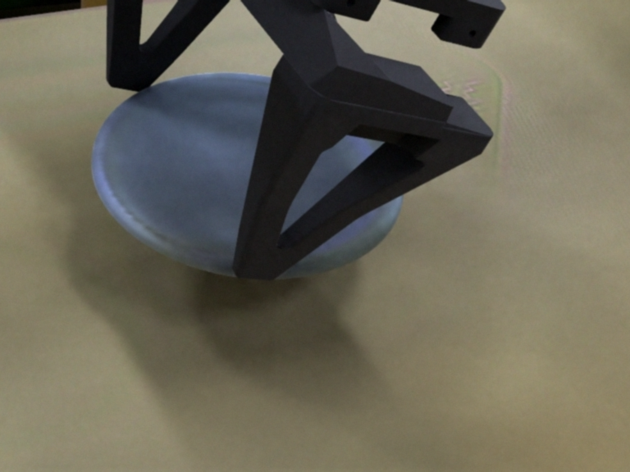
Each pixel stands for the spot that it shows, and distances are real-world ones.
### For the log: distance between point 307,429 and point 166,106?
0.120 m

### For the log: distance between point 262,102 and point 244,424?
0.115 m

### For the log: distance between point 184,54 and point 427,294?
0.154 m

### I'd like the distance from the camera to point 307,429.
0.436 m

